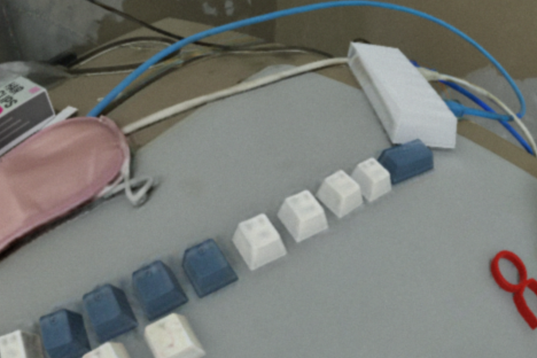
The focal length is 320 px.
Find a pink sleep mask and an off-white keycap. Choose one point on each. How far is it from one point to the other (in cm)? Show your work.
Pink sleep mask: pixel (46, 195), depth ≈ 14.2 cm
Off-white keycap: pixel (339, 197), depth ≈ 14.9 cm
Gap in the image plane ≈ 14.6 cm
Depth gap = 14.9 - 14.2 = 0.7 cm
Straight-line distance = sqrt(gap in the image plane^2 + depth gap^2) = sqrt(14.6^2 + 0.7^2) = 14.6 cm
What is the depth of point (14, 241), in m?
0.126
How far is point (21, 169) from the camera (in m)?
0.153
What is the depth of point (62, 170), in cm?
15.3
